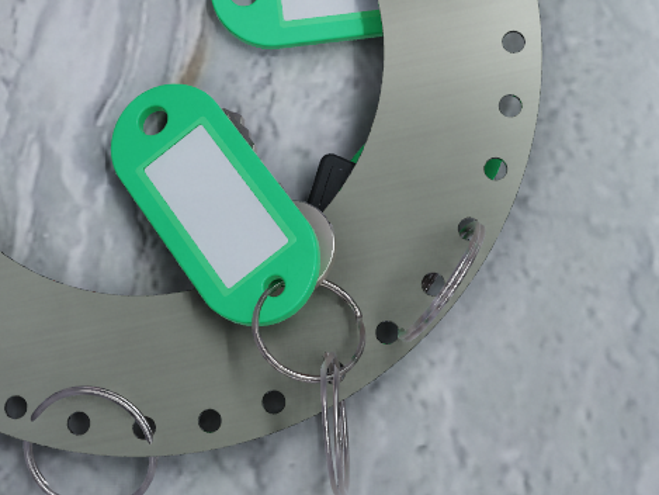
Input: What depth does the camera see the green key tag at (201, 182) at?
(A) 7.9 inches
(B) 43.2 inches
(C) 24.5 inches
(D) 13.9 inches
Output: A
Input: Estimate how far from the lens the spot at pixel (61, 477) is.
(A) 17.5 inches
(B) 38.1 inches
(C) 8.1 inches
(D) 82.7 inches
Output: C
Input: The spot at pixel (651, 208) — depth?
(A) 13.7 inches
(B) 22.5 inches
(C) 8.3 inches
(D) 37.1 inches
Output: C
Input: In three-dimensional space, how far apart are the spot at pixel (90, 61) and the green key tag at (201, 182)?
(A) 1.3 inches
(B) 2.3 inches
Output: A
